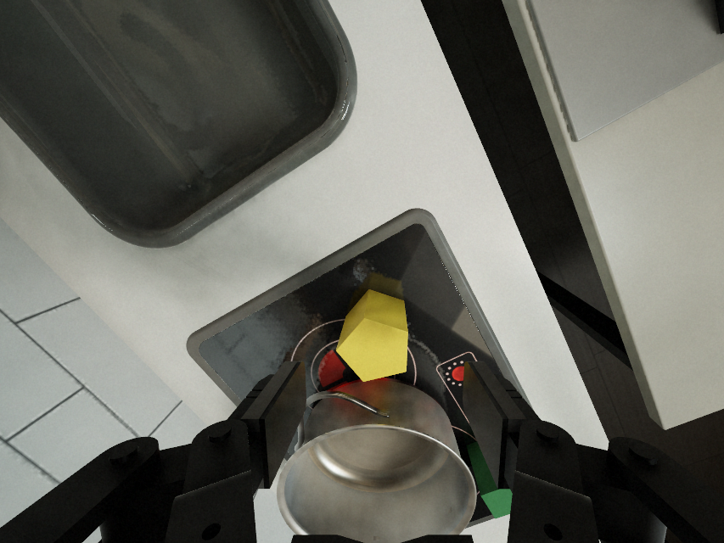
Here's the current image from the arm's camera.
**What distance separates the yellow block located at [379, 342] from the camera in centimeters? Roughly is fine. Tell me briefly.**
The distance from the camera to the yellow block located at [379, 342] is 15 centimetres.

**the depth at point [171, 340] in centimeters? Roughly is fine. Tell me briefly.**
From where the picture was taken, point [171, 340] is about 22 centimetres away.

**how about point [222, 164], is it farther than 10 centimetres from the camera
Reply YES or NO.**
YES

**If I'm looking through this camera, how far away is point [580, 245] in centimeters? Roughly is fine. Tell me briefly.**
Point [580, 245] lies at roughly 70 centimetres from the camera.

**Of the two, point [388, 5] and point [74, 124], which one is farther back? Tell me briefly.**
Comparing how far point [388, 5] and point [74, 124] are from the camera, the farther is point [74, 124].

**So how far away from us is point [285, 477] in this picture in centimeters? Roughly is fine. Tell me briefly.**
Looking through the camera, point [285, 477] is about 17 centimetres away.

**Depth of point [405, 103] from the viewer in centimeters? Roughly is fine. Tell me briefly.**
From the viewpoint of this photo, point [405, 103] is 15 centimetres away.

